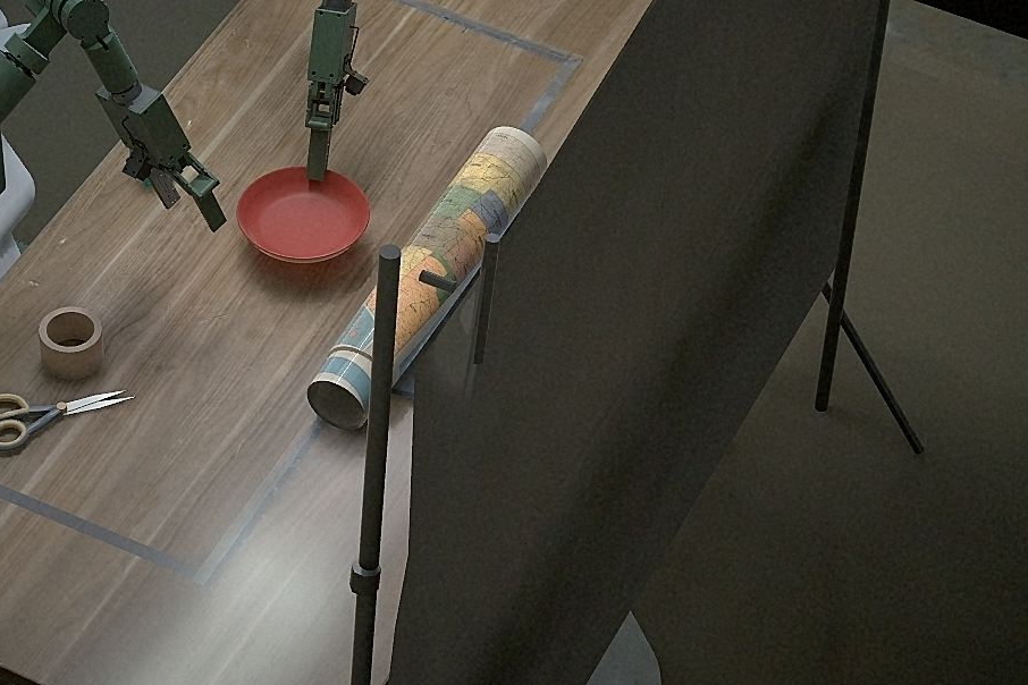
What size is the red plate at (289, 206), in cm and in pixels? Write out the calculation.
Real size ≈ 17.2 cm
Edges: (236, 214), (369, 214)
Apparent size = 369 − 236 = 133 px
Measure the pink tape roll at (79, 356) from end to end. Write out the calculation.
Real size ≈ 9.3 cm
Edges: (68, 306), (74, 378)
Apparent size = √((74 − 68)² + (378 − 306)²) = 72 px
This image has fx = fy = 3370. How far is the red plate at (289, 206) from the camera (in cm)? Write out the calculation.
Depth = focal length × real size / apparent size = 3370 × 17.2 / 133 = 435.8 cm
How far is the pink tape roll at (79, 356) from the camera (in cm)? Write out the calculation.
Depth = focal length × real size / apparent size = 3370 × 9.3 / 72 = 435.3 cm
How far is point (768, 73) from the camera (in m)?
4.244
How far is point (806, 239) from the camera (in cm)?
482.1
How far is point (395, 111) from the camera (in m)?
4.563
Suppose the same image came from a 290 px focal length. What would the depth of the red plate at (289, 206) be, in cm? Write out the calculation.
Depth = focal length × real size / apparent size = 290 × 17.2 / 133 = 37.5 cm
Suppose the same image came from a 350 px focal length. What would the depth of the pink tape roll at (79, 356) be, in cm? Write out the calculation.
Depth = focal length × real size / apparent size = 350 × 9.3 / 72 = 45.2 cm
